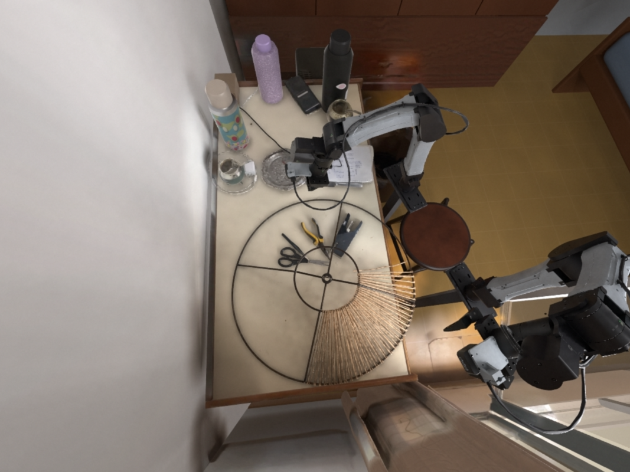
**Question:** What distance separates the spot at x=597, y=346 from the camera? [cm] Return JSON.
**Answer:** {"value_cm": 38.8}

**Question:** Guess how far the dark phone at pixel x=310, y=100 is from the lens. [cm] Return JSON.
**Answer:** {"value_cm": 115.3}

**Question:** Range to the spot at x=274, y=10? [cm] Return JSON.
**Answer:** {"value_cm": 153.9}

